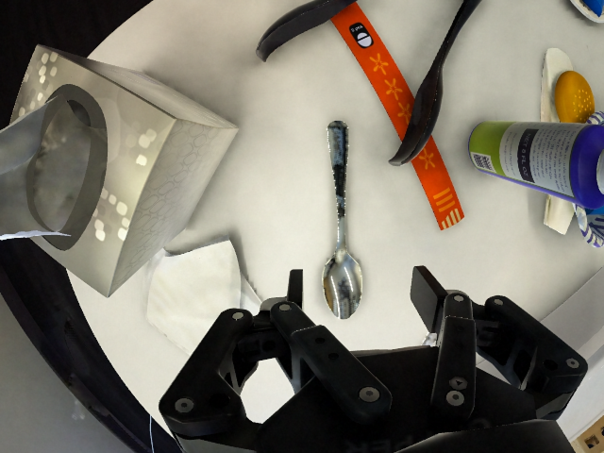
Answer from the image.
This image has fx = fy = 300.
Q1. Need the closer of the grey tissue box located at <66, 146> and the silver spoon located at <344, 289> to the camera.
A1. grey tissue box

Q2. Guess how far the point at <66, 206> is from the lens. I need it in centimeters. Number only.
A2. 15.3

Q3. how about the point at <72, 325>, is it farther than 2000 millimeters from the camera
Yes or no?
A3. No.

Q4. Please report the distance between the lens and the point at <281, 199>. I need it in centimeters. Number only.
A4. 26.2

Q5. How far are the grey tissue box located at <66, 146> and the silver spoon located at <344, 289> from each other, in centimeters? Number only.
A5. 25.4

